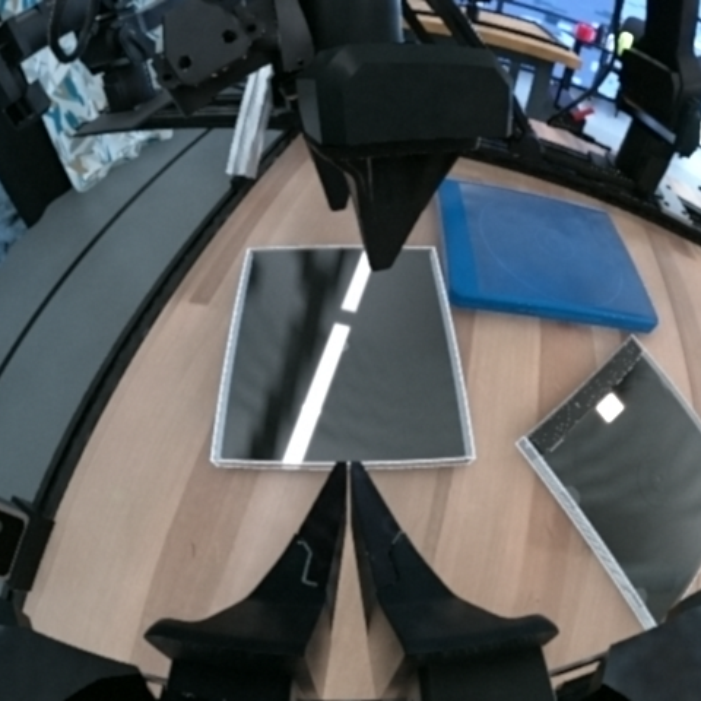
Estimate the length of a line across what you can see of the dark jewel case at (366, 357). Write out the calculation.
Actual span ~ 12.4 cm
Opposite edges: (226, 357), (458, 357)
Apparent span = 458 - 226 = 232 px
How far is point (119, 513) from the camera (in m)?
0.16
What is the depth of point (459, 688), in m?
0.04
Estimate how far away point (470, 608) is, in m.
0.06
